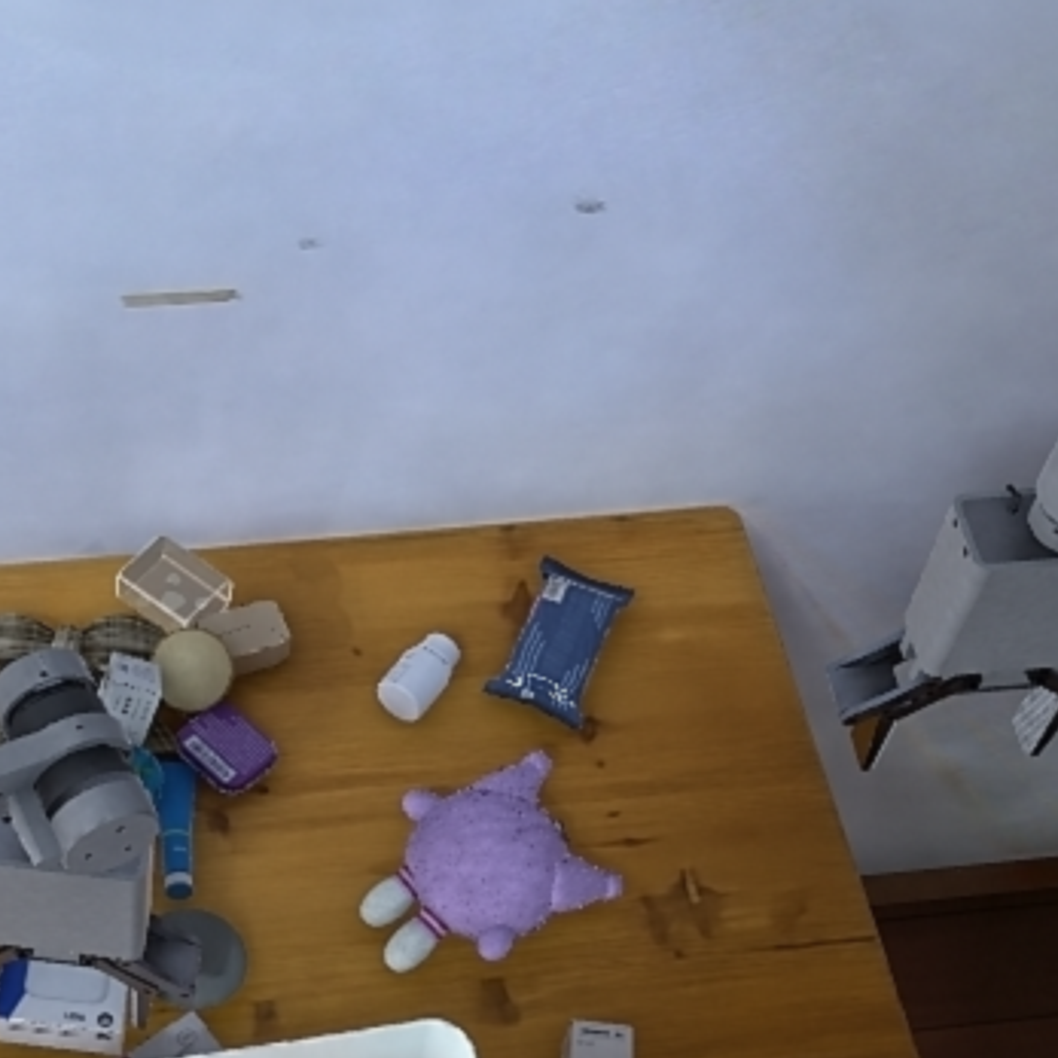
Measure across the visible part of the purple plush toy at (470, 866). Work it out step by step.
True size ≈ 12.5 cm
Edges: (366, 923), (551, 823)
Apparent size = √((551 - 366)² + (923 - 823)²) = 210 px
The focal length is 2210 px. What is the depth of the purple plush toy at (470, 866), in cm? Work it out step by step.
Depth = focal length · true size / apparent size = 2210 · 12.5 / 210 = 131.5 cm
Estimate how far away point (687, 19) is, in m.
1.15
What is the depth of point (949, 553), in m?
1.03
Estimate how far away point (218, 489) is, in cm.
142.5
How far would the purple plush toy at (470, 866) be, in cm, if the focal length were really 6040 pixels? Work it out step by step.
Depth = focal length · true size / apparent size = 6040 · 12.5 / 210 = 359.5 cm
